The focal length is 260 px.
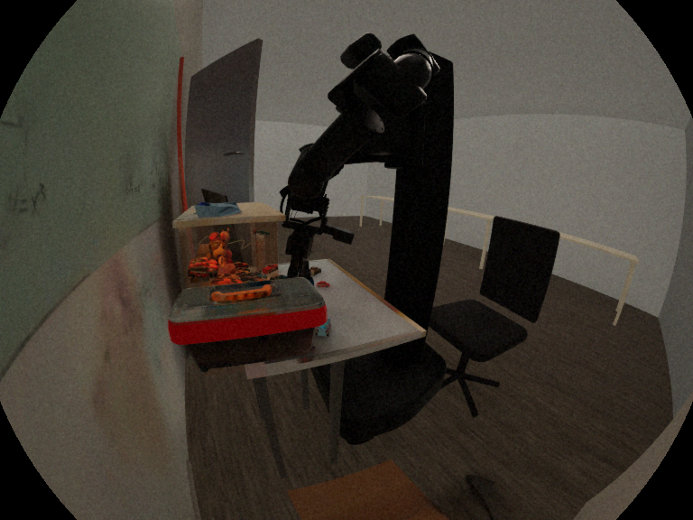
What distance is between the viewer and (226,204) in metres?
0.467

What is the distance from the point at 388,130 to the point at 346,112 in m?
0.398

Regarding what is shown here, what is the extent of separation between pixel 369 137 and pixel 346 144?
1.67 inches

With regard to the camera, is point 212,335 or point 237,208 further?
point 237,208

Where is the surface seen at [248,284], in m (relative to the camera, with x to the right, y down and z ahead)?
(-0.182, 0.046, 0.455)

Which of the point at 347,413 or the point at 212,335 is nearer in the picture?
the point at 212,335

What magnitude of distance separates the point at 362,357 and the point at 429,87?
3.762ft

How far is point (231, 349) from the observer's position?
0.393 m

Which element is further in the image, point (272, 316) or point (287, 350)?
point (287, 350)

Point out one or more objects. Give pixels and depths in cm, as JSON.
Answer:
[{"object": "blue cloth", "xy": [217, 209], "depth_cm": 44.3}]

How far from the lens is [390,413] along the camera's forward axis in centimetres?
81.6

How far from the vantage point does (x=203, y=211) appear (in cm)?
43.5

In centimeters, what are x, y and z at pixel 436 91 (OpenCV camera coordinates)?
(31.8, -59.6, 74.1)

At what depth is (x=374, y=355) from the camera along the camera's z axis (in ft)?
3.768

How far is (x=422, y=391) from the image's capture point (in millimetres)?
917

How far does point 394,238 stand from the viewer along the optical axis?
38.51 inches

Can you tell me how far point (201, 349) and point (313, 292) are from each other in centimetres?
22.0

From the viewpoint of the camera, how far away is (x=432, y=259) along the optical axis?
0.937 metres
